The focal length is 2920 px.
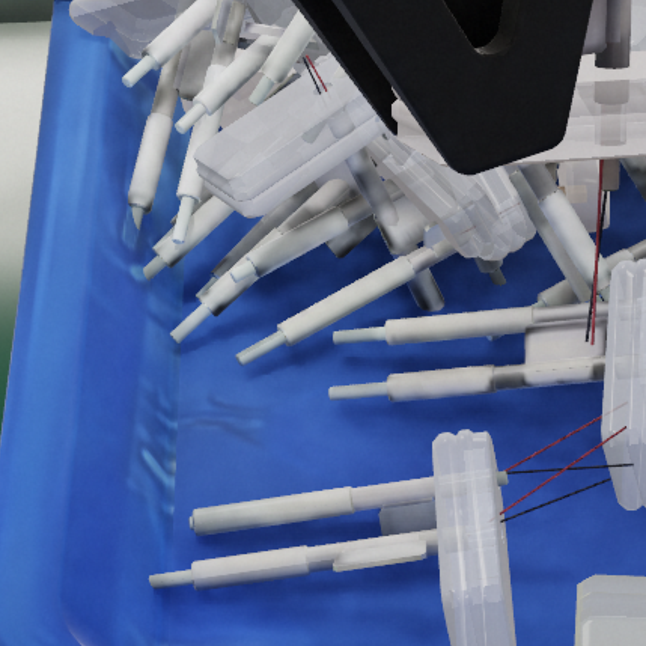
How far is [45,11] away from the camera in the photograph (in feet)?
2.558

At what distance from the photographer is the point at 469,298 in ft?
1.890

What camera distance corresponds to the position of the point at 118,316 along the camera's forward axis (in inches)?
21.45

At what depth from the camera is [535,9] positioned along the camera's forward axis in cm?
35.3

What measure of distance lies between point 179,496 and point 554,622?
0.075 metres

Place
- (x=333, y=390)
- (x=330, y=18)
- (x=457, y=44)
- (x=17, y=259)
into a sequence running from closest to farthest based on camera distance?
(x=457, y=44) → (x=330, y=18) → (x=333, y=390) → (x=17, y=259)

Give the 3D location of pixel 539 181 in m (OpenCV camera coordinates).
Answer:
(0.040, -0.026, 0.544)

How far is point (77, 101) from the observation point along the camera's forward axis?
589 mm

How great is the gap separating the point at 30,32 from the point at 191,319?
0.233 meters

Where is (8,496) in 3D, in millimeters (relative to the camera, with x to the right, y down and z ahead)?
(-53, 29, 488)

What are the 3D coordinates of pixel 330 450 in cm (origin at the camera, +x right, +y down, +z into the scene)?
(0.1, 2.4, 53.9)

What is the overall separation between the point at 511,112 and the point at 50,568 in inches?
5.84

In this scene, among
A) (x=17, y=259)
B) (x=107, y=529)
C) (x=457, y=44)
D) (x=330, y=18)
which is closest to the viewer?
(x=457, y=44)

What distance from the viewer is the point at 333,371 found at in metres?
0.559

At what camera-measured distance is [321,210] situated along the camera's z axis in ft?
1.846

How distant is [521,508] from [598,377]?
0.029m

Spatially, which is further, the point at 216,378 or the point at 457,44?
the point at 216,378

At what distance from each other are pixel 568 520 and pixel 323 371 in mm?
63

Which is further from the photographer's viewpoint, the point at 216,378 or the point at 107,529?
the point at 216,378

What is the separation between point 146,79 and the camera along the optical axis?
0.621 meters

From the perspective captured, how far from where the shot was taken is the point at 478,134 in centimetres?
35.8

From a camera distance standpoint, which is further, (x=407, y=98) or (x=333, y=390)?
(x=333, y=390)

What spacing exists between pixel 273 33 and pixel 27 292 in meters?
0.077
